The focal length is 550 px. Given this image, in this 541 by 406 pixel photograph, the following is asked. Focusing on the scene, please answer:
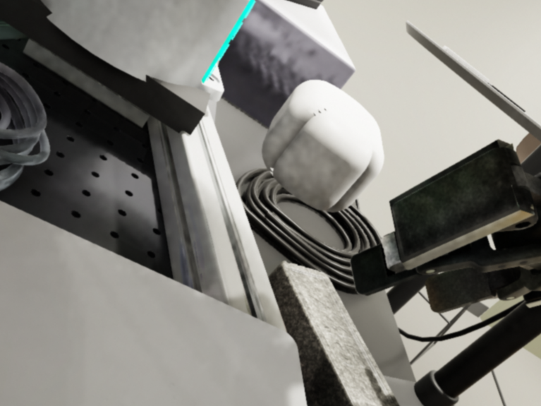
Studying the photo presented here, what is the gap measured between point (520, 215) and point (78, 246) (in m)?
0.174

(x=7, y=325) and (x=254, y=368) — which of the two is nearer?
(x=7, y=325)

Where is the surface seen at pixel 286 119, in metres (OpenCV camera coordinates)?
(0.014, -0.077, 0.512)

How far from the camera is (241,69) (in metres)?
0.665

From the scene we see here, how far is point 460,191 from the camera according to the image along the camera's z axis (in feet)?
0.750

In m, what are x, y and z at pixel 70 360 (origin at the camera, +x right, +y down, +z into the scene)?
(-0.068, 0.054, 0.183)

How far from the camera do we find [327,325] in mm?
368

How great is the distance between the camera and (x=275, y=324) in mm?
283

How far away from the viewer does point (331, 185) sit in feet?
1.652

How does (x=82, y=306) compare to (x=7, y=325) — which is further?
(x=82, y=306)

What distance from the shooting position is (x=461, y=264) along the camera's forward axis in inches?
10.14

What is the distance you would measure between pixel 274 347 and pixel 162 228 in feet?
0.447

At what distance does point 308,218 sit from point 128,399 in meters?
0.388

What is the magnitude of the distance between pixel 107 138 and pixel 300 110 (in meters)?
0.180

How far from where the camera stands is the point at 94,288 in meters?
0.214

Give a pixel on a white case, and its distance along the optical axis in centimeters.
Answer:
[343, 157], 49.1 centimeters

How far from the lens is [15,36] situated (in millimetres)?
431

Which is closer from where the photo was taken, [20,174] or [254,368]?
[254,368]
